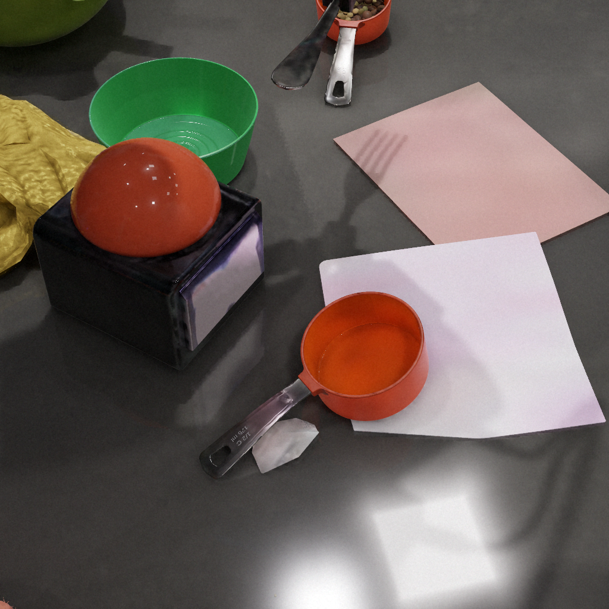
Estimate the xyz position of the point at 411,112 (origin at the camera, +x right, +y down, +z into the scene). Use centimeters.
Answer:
(8.2, -14.8, 86.9)

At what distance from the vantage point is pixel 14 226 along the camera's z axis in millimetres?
746

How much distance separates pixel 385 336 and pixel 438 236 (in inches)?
4.43

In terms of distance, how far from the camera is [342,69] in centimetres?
88.3

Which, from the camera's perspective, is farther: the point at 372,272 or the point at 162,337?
the point at 372,272

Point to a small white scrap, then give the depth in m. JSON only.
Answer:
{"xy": [283, 443], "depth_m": 0.658}

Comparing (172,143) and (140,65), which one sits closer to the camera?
(172,143)

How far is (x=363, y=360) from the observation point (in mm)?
690

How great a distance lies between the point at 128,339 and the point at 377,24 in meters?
0.362

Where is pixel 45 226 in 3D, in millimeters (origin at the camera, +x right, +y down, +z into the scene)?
(-156, -47, 681)

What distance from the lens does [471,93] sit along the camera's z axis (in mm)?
885

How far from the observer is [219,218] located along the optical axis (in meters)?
0.684

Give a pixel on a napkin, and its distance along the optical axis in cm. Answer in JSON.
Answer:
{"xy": [443, 180], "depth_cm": 81.6}

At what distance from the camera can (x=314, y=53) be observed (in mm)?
664

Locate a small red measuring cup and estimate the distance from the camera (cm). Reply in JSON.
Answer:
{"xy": [352, 34], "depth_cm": 89.7}

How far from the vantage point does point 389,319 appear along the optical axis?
2.286ft

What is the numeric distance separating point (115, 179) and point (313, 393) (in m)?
0.168

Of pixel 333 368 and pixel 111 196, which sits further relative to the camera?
pixel 333 368

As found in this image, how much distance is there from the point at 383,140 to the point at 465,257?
0.438 ft

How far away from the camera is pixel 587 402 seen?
0.681 meters

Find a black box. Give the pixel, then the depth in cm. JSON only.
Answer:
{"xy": [143, 259], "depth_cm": 66.0}
